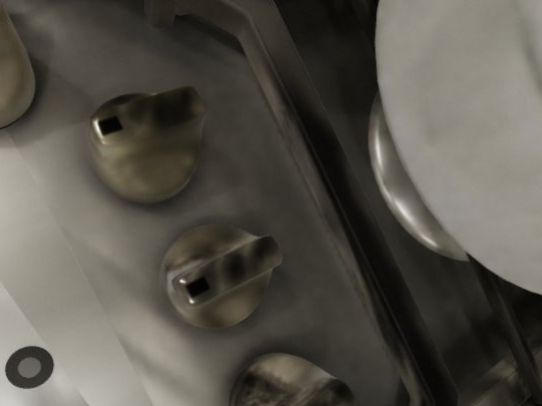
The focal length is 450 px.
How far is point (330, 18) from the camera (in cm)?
27.2
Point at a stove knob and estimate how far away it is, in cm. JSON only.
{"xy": [196, 279], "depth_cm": 15.7}
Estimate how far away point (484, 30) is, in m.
0.127
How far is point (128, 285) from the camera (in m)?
0.193
